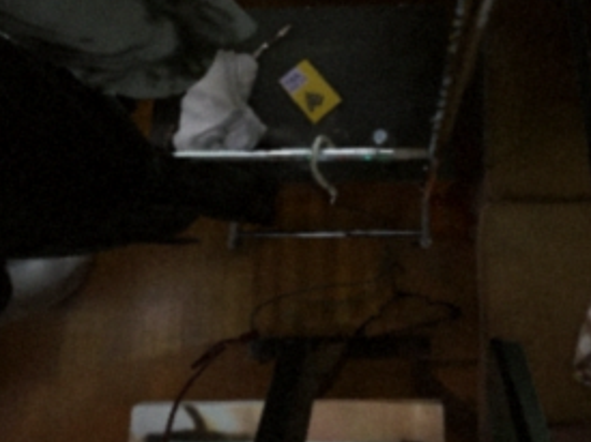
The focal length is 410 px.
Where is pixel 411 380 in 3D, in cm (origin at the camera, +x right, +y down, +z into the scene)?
(43.7, 55.9, 150.9)

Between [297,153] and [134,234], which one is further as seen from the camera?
[134,234]

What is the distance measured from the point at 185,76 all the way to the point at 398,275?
137.2 centimetres

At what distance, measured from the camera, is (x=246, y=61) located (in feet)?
4.05

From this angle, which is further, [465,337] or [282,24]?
[465,337]

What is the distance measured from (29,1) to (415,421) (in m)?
0.85

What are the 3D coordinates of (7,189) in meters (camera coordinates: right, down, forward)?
(-0.369, -0.055, 0.662)

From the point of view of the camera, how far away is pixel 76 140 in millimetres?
684

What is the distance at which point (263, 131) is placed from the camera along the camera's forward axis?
1205 millimetres

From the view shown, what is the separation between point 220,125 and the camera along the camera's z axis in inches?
47.76

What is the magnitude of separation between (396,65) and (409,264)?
0.76 metres

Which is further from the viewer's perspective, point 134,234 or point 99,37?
point 134,234

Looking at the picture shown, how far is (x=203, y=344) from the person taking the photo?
68.56 inches

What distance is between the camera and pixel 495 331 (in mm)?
1028

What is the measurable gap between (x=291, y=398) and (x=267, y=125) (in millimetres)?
1175

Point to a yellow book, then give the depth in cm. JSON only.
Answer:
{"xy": [304, 78], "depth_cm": 117.9}

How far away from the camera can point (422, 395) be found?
4.907 feet

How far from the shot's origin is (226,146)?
3.957ft
